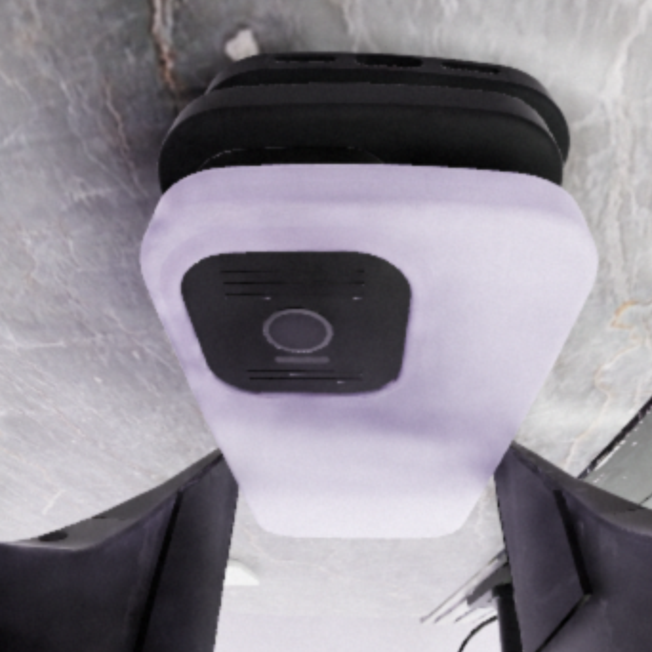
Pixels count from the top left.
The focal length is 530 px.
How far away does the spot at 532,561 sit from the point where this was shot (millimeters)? About 105 millimetres from the camera.
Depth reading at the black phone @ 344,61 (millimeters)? It's about 91 millimetres away.
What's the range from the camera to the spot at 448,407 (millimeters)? Somewhere near 109 millimetres.
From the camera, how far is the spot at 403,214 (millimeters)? Its depth is about 71 millimetres.
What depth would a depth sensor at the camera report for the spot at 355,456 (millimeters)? Estimated at 129 millimetres.
